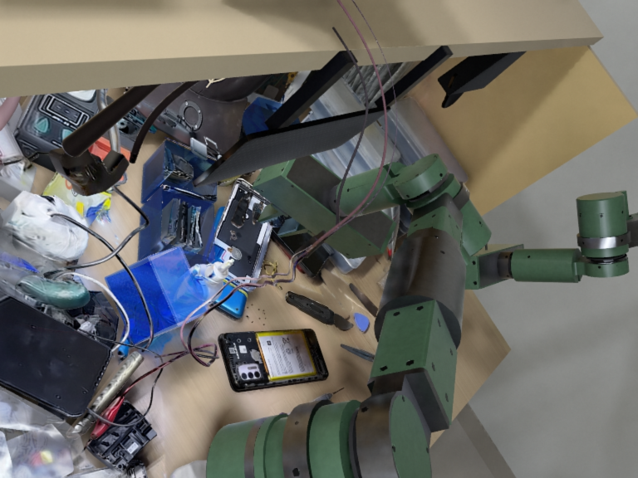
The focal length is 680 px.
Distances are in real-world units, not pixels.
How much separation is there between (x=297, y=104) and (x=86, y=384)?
1.171 feet

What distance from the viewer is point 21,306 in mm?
631

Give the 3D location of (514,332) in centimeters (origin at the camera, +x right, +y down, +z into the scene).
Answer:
(63.4, 30.3, 219.6)

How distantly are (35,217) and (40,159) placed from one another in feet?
0.42

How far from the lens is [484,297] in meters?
2.22

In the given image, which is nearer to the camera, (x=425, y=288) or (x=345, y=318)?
(x=425, y=288)

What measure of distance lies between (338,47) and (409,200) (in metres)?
0.24

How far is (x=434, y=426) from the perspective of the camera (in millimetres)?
400

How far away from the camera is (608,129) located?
1069mm

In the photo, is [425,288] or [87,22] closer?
[87,22]

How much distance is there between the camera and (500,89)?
1.14 meters

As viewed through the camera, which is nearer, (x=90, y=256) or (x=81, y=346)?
(x=81, y=346)

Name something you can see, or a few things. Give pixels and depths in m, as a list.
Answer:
- black folding knife (331, 319): 0.975 m
- black open phone (286, 357): 0.875 m

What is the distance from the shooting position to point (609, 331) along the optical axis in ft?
6.66

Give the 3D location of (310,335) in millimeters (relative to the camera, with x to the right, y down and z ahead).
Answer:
(-12, 132, 927)

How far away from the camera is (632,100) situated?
183.8cm

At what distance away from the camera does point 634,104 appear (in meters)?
1.84

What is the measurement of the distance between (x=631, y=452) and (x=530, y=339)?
44.8 cm
